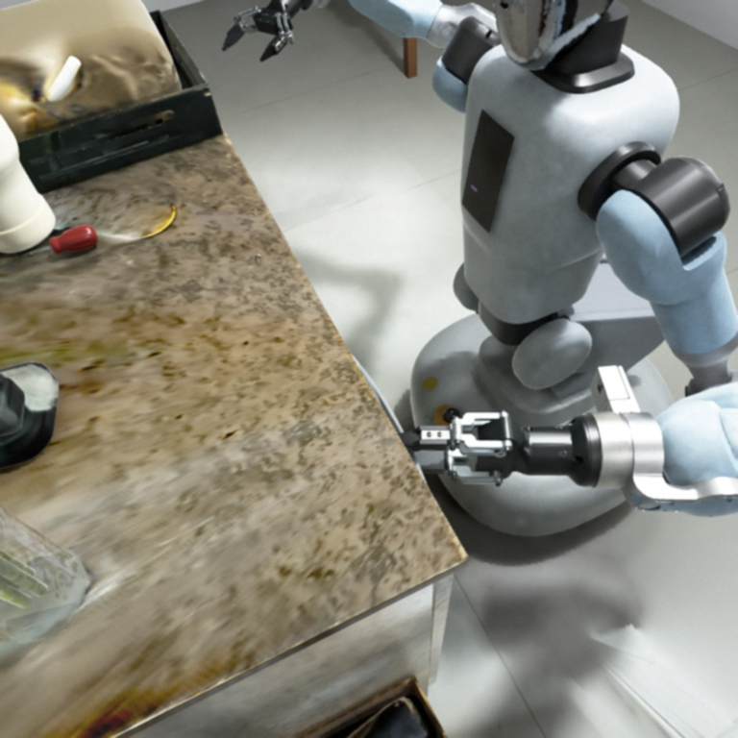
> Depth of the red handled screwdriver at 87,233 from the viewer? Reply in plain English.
I'd estimate 686 millimetres.
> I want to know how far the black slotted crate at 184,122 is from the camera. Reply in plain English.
The black slotted crate at 184,122 sits about 798 millimetres away.
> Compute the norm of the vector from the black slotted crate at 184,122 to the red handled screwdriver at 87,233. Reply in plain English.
Roughly 228 millimetres in a straight line.
